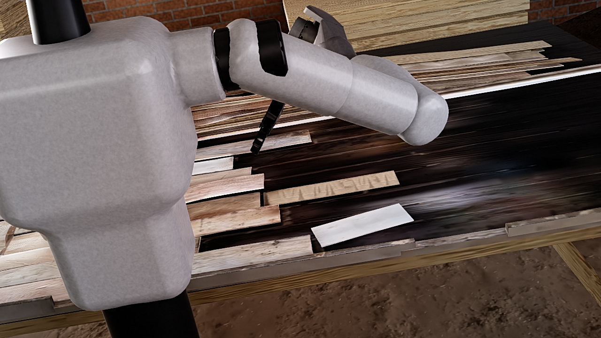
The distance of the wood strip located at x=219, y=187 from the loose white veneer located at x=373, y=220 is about 39 cm.
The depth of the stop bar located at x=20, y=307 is 116 cm.
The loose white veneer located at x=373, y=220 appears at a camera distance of 126 cm.
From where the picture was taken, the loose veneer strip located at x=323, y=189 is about 141 cm away.
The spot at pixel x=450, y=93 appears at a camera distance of 179 cm.
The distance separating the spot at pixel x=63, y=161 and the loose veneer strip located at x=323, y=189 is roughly 71 cm.
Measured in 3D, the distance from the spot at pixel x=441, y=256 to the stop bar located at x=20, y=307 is 79 cm.
